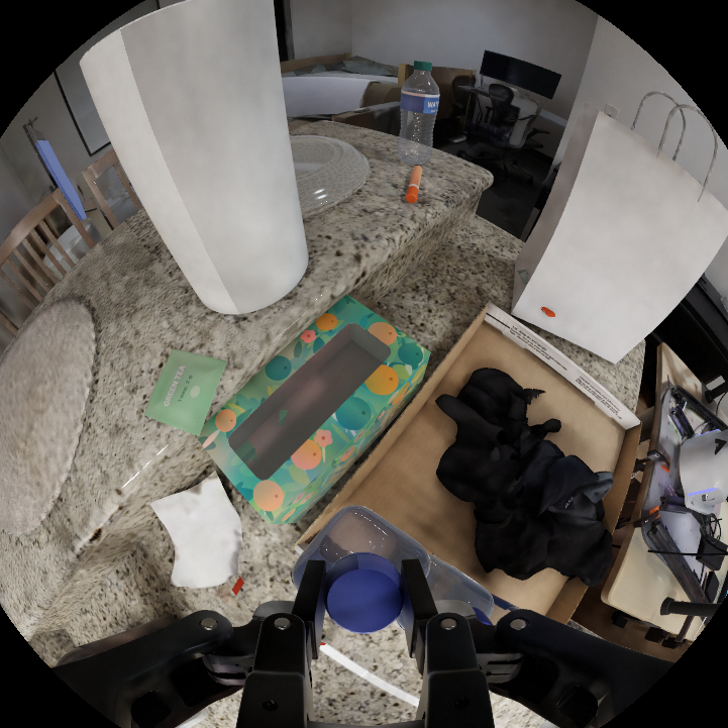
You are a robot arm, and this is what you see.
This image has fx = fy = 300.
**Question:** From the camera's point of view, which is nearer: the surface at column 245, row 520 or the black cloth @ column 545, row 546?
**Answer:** The black cloth @ column 545, row 546

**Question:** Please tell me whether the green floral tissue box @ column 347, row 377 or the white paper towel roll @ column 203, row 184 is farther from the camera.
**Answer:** The green floral tissue box

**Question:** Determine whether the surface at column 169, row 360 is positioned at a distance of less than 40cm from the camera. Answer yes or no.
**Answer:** Yes

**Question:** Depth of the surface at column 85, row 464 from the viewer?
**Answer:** About 20.3cm

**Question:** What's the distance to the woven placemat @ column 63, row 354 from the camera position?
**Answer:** About 26.0cm

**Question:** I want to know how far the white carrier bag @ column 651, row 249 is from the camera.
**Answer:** About 22.7cm

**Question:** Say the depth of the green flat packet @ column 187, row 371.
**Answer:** About 25.3cm

